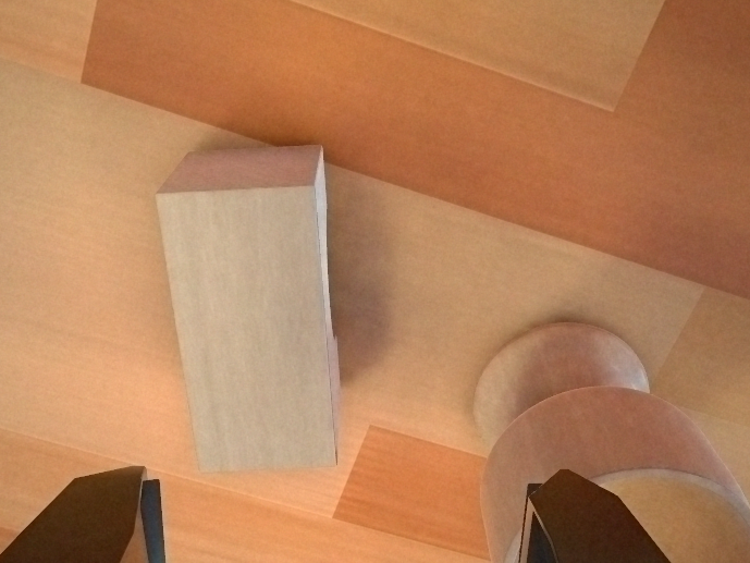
In the hand cam, gripper up or down to aim squarely at the wooden block?
up
How much more forward travel do the fingers need to be level with the wooden block, in inches? Number only.
1.9
right of the claw: the wooden block?
no
What left/right and up/down correction puts the point at column 365, row 71 dead ahead of the jaws, in inches? Number only. Use signs: + is right and down.
(+0.2, -1.7)
Q: how far are the fingertips from the point at column 576, row 54, in inches? Number only.
4.0
